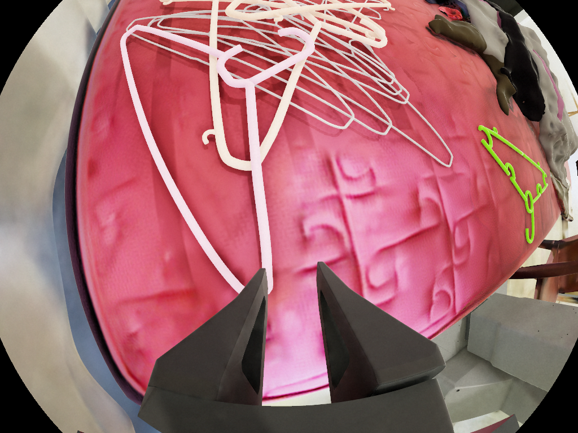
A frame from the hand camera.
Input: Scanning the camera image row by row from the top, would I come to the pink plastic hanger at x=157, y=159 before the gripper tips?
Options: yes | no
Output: yes
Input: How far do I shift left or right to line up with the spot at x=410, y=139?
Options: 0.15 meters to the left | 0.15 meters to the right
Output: 0.15 meters to the right
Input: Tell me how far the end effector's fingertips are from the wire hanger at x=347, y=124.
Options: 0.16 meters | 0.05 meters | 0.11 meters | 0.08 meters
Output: 0.16 meters
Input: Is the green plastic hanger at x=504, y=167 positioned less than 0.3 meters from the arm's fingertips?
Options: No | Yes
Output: No
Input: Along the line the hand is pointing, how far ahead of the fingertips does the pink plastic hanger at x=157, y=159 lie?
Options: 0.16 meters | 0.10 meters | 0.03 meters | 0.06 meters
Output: 0.10 meters
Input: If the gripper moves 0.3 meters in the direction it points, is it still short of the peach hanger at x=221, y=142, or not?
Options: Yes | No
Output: No
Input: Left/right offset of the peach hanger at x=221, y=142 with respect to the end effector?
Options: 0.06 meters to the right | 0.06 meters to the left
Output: 0.06 meters to the left
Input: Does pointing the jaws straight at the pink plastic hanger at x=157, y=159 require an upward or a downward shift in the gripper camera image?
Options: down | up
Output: up
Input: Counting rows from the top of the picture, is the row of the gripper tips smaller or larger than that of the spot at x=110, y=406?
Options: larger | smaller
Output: smaller
